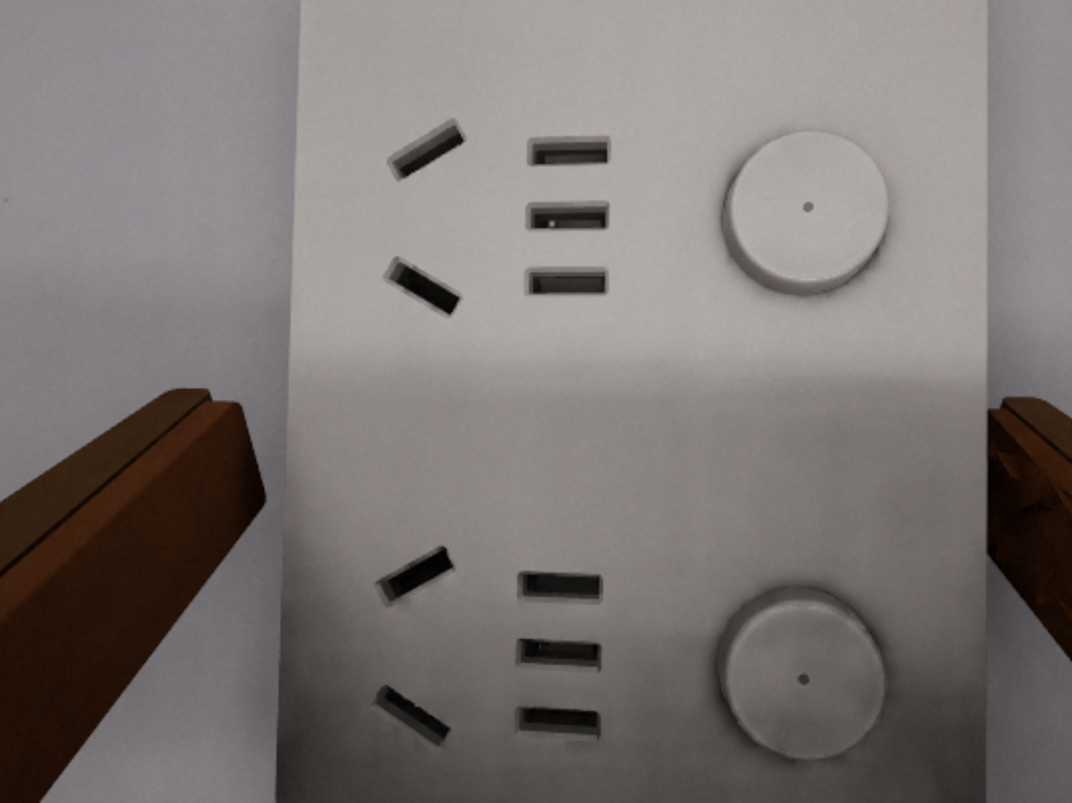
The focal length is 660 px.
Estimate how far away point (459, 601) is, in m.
0.064
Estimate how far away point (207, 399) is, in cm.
6.4
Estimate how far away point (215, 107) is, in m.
0.101
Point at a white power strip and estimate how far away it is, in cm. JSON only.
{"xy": [550, 87], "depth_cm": 6.4}
